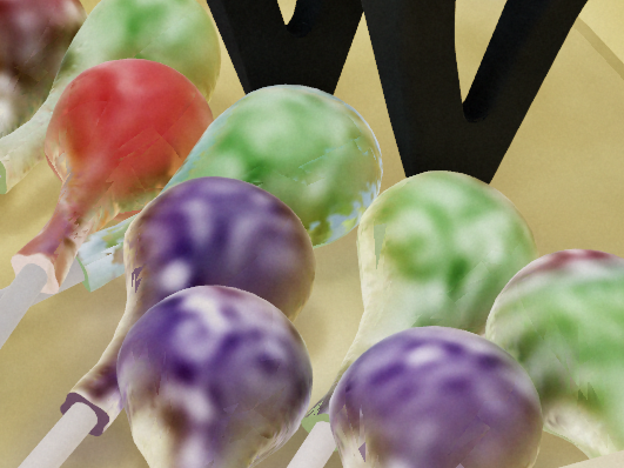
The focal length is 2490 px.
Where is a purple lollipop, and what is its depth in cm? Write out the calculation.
Position in the image: (214, 398)
Endpoints: (130, 427), (312, 383)
Apparent size = √((312 − 130)² + (427 − 383)²) = 187 px
True size ≈ 2.6 cm
Depth = focal length × true size ÷ apparent size = 2490 × 2.6 ÷ 187 = 34.6 cm
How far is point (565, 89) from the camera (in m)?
0.44
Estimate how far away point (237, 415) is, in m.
0.34
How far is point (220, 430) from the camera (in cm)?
33.5
